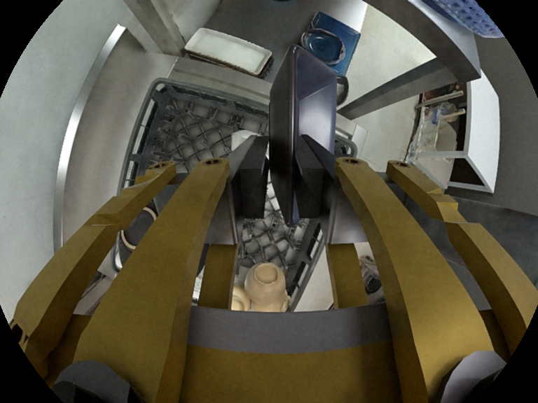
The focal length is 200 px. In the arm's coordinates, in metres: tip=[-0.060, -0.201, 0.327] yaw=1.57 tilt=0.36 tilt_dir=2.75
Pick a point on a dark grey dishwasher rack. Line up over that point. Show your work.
Dark grey dishwasher rack: at (142, 157)
Spot straight below the gripper: (256, 164)
Gap right in the picture ≈ -0.282 m
Gap up in the picture ≈ 0.030 m
Picture right, in the arm's axes = (cos(yaw), sin(yaw)) = (cos(1.57), sin(1.57)) = (0.001, 1.000)
Picture up, in the arm's axes = (-sin(yaw), cos(yaw)) = (-1.000, 0.001)
Move = gap right × picture right + gap up × picture up = -0.282 × (0.001, 1.000) + 0.030 × (-1.000, 0.001) = (-0.030, -0.282) m
New position = tip + move = (-0.060, -0.201) + (-0.030, -0.282) = (-0.090, -0.483) m
Length of the move = √((-0.030)² + (-0.282)²) = 0.284 m
Lined up before moving (within 0.02 m)? 0.284 ≥ 0.02, so no
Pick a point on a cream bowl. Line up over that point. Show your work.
Cream bowl: at (257, 286)
Spot straight below the gripper: (256, 164)
Gap right in the picture ≈ -0.010 m
Gap up in the picture ≈ -0.253 m
Picture right, in the arm's axes = (cos(yaw), sin(yaw)) = (cos(1.57), sin(1.57)) = (0.001, 1.000)
Picture up, in the arm's axes = (-sin(yaw), cos(yaw)) = (-1.000, 0.001)
Move = gap right × picture right + gap up × picture up = -0.010 × (0.001, 1.000) + (-0.253) × (-1.000, 0.001) = (0.253, -0.010) m
New position = tip + move = (-0.060, -0.201) + (0.253, -0.010) = (0.193, -0.211) m
Length of the move = √(0.253² + (-0.010)²) = 0.253 m
Lined up before moving (within 0.02 m)? 0.253 ≥ 0.02, so no
